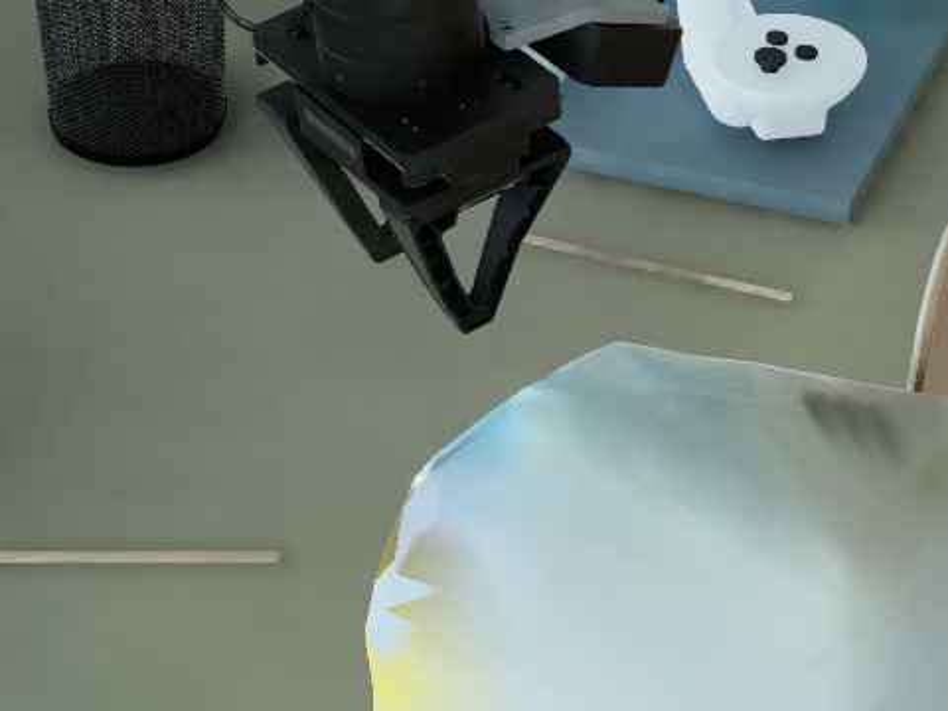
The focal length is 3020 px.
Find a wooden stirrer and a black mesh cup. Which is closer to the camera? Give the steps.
Wooden stirrer: at (28, 559), depth ≈ 116.3 cm
Black mesh cup: at (113, 111), depth ≈ 141.3 cm
Compare the depths: 116.3 < 141.3
Closer: wooden stirrer
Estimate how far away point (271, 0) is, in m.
1.499
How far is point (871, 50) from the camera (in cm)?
146.3
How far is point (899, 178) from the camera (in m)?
1.399
